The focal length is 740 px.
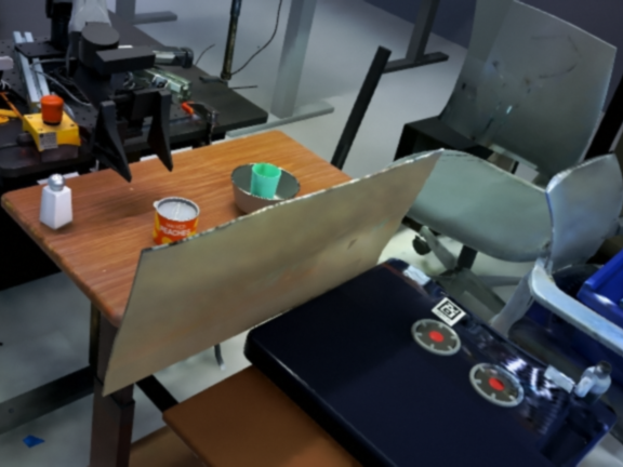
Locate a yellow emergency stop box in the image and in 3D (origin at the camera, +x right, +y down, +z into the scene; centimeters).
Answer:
[41, 132], at (-45.4, -17.0, 122.9)

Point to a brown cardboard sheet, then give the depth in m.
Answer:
(174, 283), 0.909 m

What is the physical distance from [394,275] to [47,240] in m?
0.612

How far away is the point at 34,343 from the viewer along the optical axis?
1.929 m

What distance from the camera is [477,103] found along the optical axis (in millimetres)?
2249

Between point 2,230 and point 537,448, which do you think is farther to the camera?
point 2,230

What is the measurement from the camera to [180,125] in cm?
147.8

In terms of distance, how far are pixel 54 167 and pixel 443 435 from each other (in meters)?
0.790

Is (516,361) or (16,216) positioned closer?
(16,216)

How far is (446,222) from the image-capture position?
75.41 inches

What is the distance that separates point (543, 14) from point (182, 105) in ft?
3.719

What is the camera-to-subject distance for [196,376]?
1.954 m

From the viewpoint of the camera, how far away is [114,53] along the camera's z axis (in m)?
1.088

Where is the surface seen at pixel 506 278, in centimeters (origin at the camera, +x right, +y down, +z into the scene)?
(65.2, 15.0, 247.8)

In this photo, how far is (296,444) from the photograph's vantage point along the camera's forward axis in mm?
1045

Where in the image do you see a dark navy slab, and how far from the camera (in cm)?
(370, 379), 111.3 cm

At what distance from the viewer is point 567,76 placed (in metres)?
2.047

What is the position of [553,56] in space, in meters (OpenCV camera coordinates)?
(0.675, -0.494, 2.074)

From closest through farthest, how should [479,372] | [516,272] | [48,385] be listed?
[479,372], [48,385], [516,272]

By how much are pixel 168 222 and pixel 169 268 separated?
0.219m
